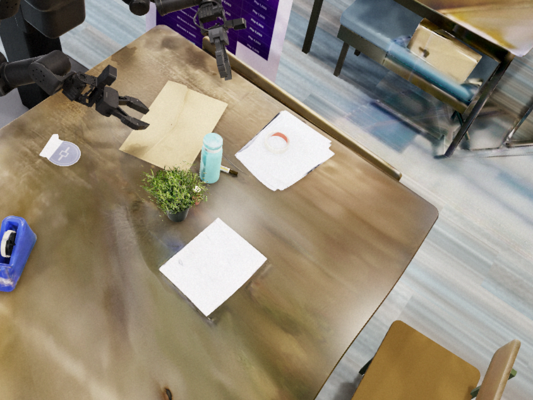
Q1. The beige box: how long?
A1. 35 centimeters.

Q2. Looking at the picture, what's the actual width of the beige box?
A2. 17 centimeters.

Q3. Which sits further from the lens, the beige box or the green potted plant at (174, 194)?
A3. The beige box.

